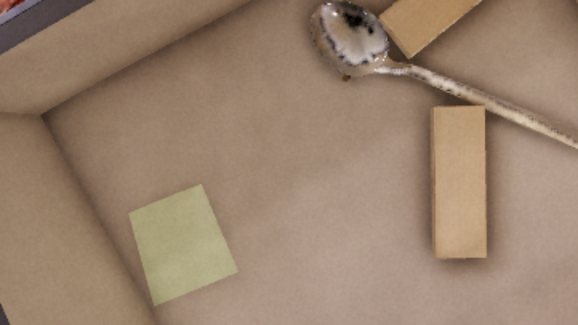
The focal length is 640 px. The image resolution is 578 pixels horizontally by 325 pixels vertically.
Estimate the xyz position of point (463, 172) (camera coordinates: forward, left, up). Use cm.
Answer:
(31.0, -8.6, -0.5)

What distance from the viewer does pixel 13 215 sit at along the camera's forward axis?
281 mm

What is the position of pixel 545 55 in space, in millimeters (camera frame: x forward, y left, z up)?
(319, -131, 55)

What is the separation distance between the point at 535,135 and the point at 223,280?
0.179 m

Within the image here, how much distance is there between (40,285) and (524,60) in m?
0.250

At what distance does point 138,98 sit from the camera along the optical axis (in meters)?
0.340

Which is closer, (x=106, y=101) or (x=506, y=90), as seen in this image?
(x=506, y=90)

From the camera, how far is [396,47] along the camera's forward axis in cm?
32.6

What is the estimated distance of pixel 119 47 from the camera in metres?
0.311

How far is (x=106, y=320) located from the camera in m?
0.306

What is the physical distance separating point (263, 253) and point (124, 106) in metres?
0.105

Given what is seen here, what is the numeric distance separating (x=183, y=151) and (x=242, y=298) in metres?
0.083

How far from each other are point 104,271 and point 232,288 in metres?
0.064

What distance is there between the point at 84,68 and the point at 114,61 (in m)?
0.017

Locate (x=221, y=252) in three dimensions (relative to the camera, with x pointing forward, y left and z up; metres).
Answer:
(0.336, 0.034, -0.047)

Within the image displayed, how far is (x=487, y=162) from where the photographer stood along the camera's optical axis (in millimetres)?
323

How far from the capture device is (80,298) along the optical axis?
0.297 m

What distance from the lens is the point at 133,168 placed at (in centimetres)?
34.2

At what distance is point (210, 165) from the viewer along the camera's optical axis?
33.8 cm
